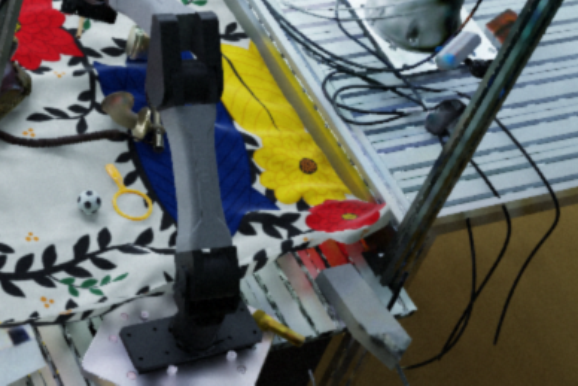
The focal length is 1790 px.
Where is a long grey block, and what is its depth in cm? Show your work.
Pixel: (359, 297)
Endpoints: (326, 268), (400, 360)
Size in the image = √((400 − 326)² + (360 − 268)²) = 118 px
True size ≈ 17.1 cm
Distance = focal length × true size ÷ size in the image = 1790 × 17.1 ÷ 118 = 259.4 cm
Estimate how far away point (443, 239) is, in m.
3.838
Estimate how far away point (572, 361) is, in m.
3.677
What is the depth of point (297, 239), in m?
2.580
